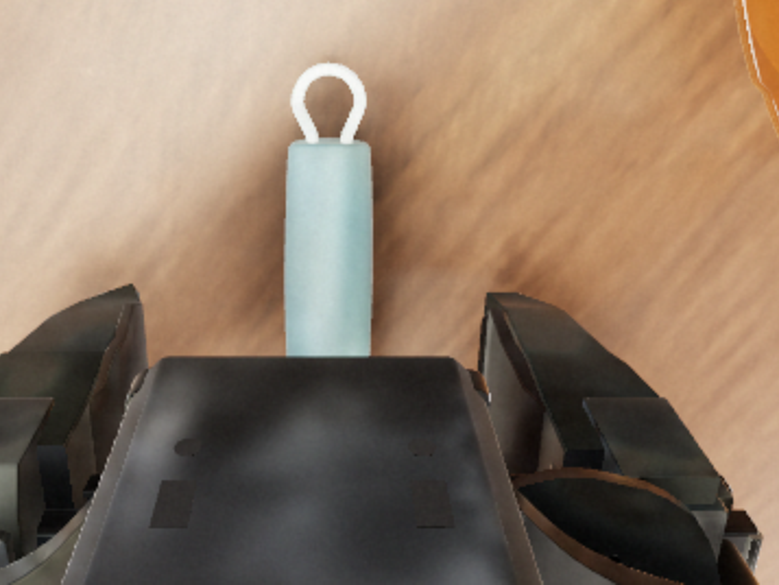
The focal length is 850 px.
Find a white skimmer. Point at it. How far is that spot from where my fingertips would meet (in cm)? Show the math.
Where the fingertips would meet: at (316, 355), depth ≈ 14.0 cm
White skimmer: at (339, 199), depth ≈ 12.8 cm
Forward = object depth - fingertip depth = 12.8 - 14.0 = -1.2 cm
Right of the fingertips ≈ 0.3 cm
Down from the fingertips ≈ -2.5 cm
Total distance = sqrt(forward^2 + right^2 + down^2) = sqrt((-1.2)^2 + 0.3^2 + (-2.5)^2) = 2.8 cm
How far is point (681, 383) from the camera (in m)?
0.152
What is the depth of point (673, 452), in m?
0.090
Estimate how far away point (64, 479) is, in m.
0.096
